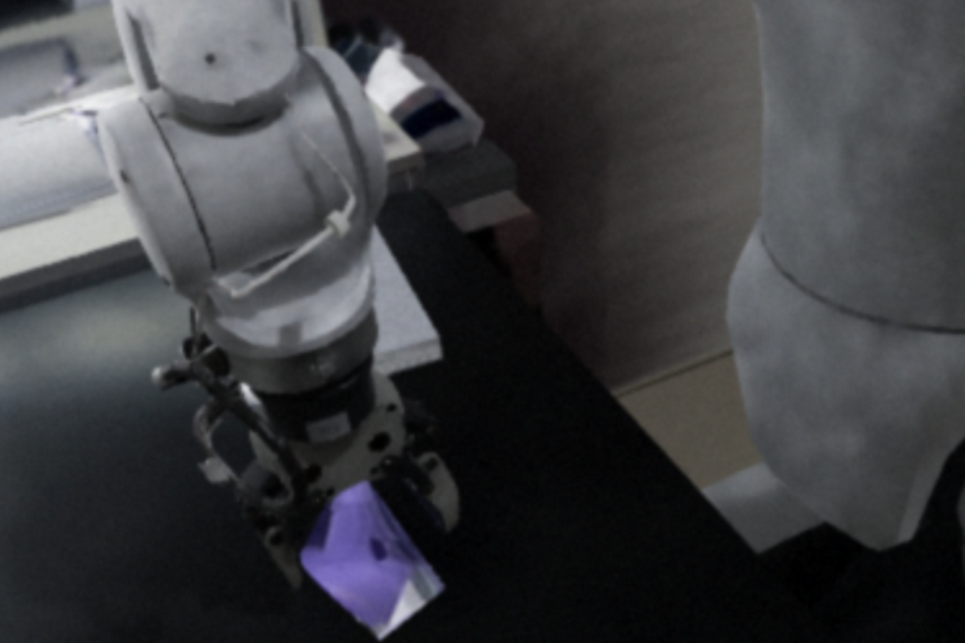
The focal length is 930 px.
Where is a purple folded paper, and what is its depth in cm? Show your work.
Pixel: (358, 531)
Edge pixels: (329, 591), (403, 532)
Span in pixels = √((403 − 329)² + (591 − 532)²) = 95 px
Real span ≈ 5.9 cm
Distance = focal length × real span / span in pixels = 930 × 5.9 / 95 = 57.8 cm
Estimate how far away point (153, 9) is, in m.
0.353
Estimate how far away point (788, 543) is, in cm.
106.0
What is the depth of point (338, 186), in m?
0.367
